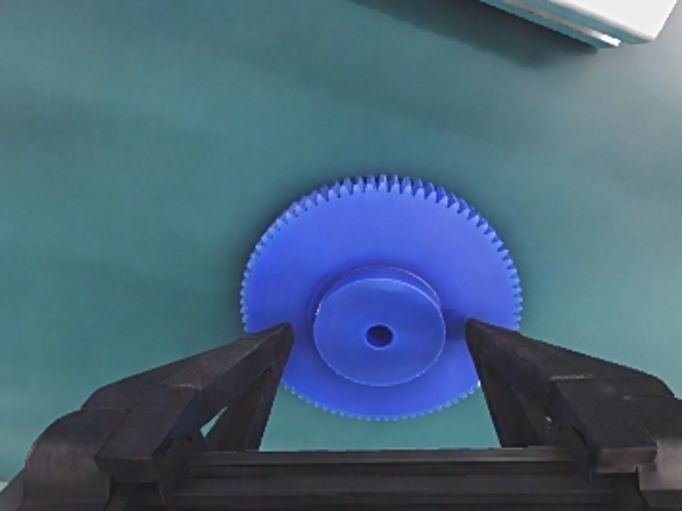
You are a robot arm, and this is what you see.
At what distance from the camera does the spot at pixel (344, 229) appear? approx. 14.9cm
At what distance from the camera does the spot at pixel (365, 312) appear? approx. 15.1cm
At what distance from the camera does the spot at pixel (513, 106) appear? approx. 13.9cm
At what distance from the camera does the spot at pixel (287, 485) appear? approx. 7.5cm
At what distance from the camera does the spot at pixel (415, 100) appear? approx. 14.3cm
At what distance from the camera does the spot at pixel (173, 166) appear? approx. 16.4cm
